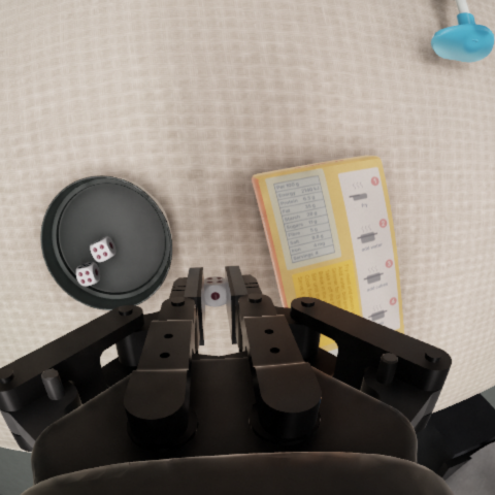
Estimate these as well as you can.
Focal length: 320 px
<question>what depth is the white die at 90,277 at
No need to be exact. Reply in plain English.</question>
<answer>7 inches.</answer>
<question>The black dish at 121,278 sits on which side of the fingers, left or right? Reply in plain English.</question>
<answer>For the black dish at 121,278, it's left.</answer>
<question>how far sideways is the white die at 90,277 from the tool tip
No need to be exact. Reply in plain English.</question>
<answer>About 3 inches to the left.</answer>
<question>Looking at this photo, what's the depth of the black dish at 121,278? No need to be exact. Reply in plain English.</question>
<answer>8 inches.</answer>
